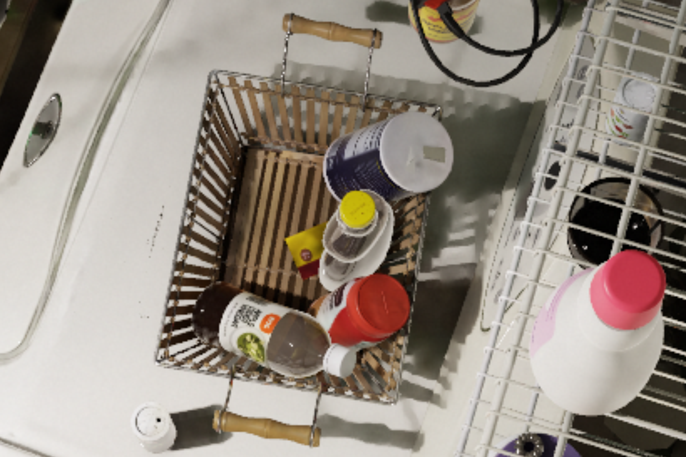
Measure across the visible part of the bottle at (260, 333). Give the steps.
True size ≈ 6.3 cm
Opposite edges: (250, 359), (272, 303)
Apparent size = √((272 − 250)² + (359 − 303)²) = 60 px
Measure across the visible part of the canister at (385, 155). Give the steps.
True size ≈ 8.3 cm
Opposite edges: (376, 122), (399, 199)
Apparent size = √((399 − 376)² + (199 − 122)²) = 80 px
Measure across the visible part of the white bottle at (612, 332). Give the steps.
True size ≈ 9.6 cm
Opposite edges: (532, 329), (663, 334)
Apparent size = √((663 − 532)² + (334 − 329)²) = 131 px
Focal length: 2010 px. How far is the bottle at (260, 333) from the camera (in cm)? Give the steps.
Distance = focal length × true size / apparent size = 2010 × 6.3 / 60 = 211.1 cm
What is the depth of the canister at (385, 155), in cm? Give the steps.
Distance = focal length × true size / apparent size = 2010 × 8.3 / 80 = 208.5 cm
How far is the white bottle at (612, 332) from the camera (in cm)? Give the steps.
Distance = focal length × true size / apparent size = 2010 × 9.6 / 131 = 147.3 cm
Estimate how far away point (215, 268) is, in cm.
217.4
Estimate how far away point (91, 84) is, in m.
2.297
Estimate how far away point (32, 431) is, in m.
2.136
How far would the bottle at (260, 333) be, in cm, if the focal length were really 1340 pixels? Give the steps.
Distance = focal length × true size / apparent size = 1340 × 6.3 / 60 = 140.7 cm
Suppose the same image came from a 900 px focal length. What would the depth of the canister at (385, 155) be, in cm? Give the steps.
Distance = focal length × true size / apparent size = 900 × 8.3 / 80 = 93.4 cm
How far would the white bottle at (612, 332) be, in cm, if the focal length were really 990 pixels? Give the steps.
Distance = focal length × true size / apparent size = 990 × 9.6 / 131 = 72.5 cm
